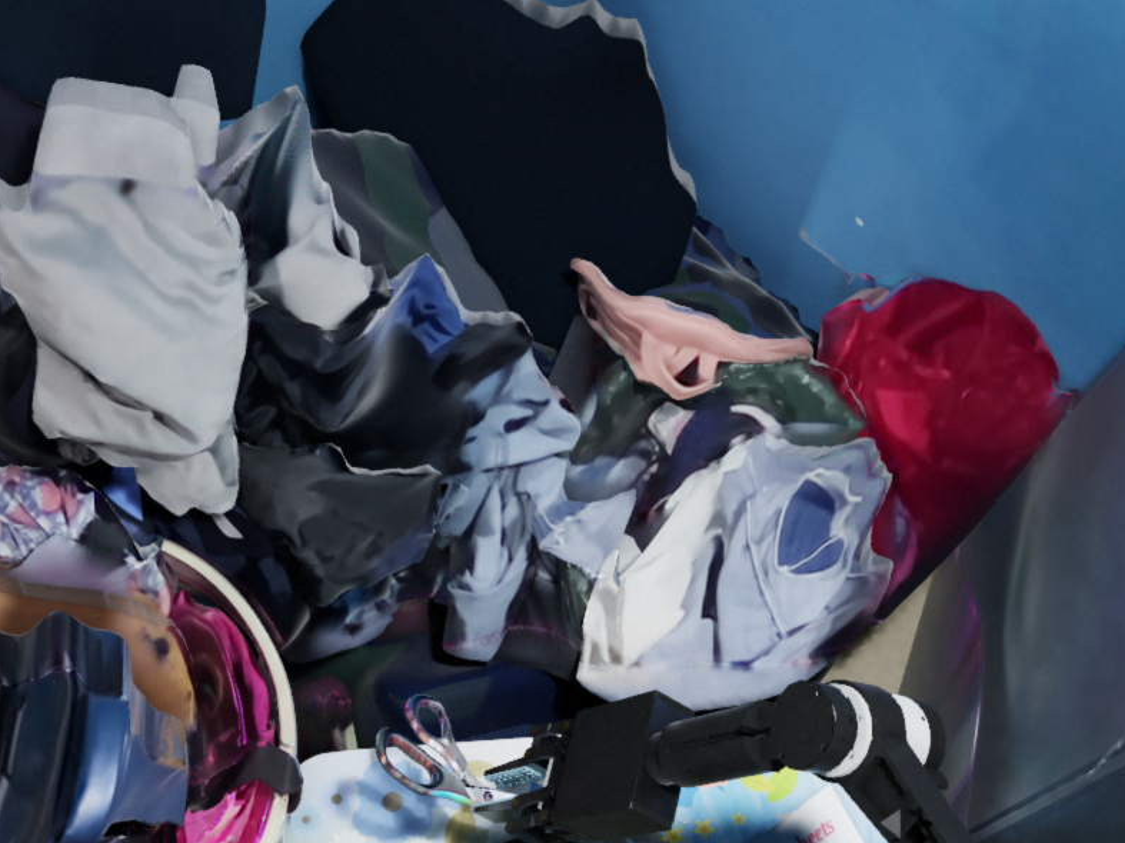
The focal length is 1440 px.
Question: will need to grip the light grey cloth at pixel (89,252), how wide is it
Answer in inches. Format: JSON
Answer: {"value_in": 7.7}

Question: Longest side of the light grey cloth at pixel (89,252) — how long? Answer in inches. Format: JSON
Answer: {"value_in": 15.1}

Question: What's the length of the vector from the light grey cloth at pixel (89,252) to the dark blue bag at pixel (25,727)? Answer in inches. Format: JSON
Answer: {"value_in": 15.5}

